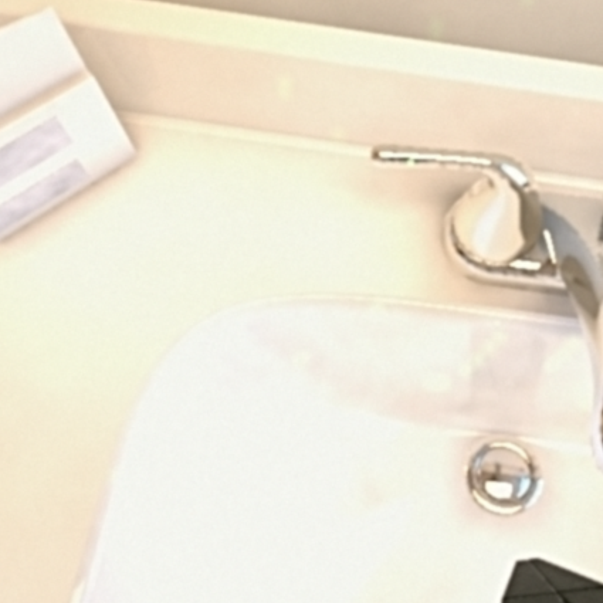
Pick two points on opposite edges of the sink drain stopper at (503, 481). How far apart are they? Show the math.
Real span ≈ 3.6 cm
Edge pixels: (503, 446), (503, 502)
Apparent span = 502 − 446 = 56 px
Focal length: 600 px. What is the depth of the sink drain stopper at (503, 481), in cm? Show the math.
Depth = focal length × real span / apparent span = 600 × 3.6 / 56 = 38.6 cm
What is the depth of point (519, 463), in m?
0.404
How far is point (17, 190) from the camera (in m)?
0.277
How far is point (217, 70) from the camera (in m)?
0.284
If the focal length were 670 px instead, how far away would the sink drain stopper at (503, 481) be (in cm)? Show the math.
Depth = focal length × real span / apparent span = 670 × 3.6 / 56 = 43.1 cm
